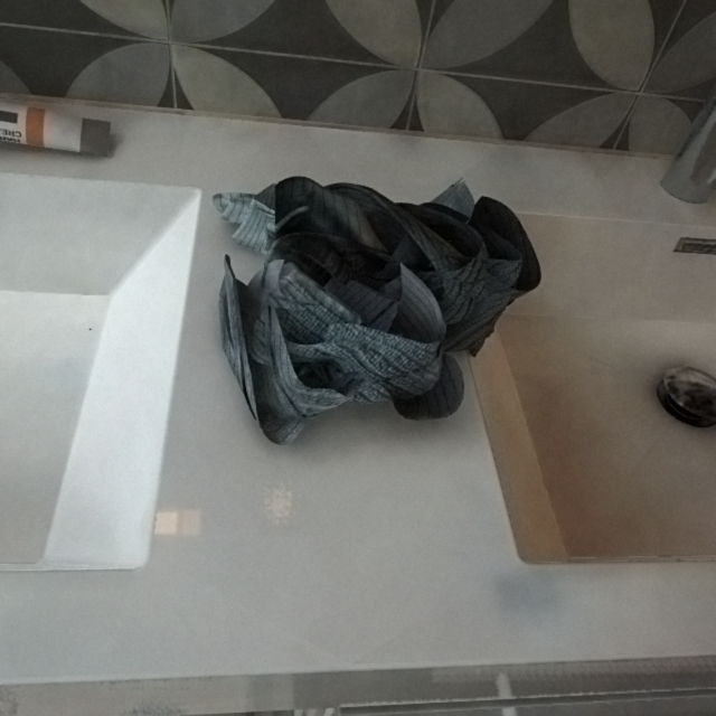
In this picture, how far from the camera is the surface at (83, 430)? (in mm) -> 485 mm
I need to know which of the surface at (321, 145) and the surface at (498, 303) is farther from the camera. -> the surface at (321, 145)
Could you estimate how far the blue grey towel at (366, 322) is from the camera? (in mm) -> 374 mm
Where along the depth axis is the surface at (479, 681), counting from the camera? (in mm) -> 327 mm
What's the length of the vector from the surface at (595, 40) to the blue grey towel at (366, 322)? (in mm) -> 405 mm
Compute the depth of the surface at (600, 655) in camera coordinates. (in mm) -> 315 mm
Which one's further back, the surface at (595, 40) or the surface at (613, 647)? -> the surface at (595, 40)
